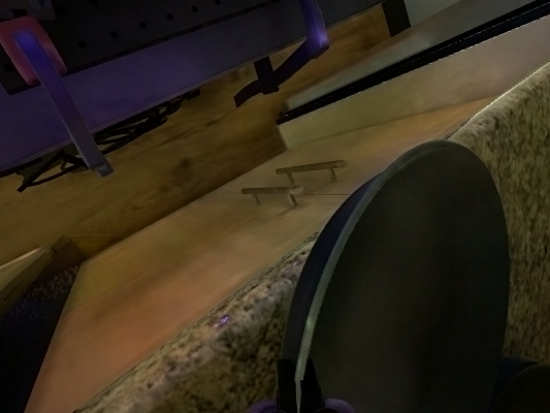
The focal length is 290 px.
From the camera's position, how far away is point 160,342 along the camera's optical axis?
26.9 centimetres

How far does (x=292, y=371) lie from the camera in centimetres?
13.2

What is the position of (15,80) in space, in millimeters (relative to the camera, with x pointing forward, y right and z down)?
(204, -183, -89)

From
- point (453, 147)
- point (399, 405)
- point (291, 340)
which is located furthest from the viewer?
point (399, 405)

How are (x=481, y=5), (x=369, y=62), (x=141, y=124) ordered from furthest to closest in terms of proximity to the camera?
(x=369, y=62) → (x=481, y=5) → (x=141, y=124)

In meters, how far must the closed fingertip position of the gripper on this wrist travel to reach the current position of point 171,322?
0.190

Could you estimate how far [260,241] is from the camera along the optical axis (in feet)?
1.276

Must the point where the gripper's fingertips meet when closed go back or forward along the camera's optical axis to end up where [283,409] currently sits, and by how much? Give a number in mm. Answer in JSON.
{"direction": "back", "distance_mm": 36}

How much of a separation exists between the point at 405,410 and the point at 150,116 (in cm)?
39.5

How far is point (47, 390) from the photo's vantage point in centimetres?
27.5

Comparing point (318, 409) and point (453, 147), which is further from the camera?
point (453, 147)

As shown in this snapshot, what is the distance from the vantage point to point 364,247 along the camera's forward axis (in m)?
0.210

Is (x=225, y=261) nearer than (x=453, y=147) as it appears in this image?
No

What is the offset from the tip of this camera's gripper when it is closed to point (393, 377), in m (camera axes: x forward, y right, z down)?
(0.100, 0.090, 0.059)

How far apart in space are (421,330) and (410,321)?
0.025 meters

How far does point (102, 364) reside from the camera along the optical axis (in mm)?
275

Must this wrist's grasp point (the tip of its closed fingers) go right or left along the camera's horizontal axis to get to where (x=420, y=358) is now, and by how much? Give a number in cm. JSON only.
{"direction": "right", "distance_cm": 12.5}

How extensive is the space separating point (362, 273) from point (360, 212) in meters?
0.086

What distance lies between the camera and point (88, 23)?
0.224 m

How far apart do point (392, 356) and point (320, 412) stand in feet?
0.556

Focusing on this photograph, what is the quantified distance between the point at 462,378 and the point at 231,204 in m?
0.508

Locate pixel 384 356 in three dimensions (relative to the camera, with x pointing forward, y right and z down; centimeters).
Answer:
(23.3, 8.8, 12.1)

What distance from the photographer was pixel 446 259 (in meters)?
0.289

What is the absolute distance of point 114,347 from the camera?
29.6 centimetres

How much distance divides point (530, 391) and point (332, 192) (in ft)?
1.017

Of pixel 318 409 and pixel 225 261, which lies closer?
pixel 318 409

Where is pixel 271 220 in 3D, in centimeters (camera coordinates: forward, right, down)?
(44.6, -0.5, 2.2)
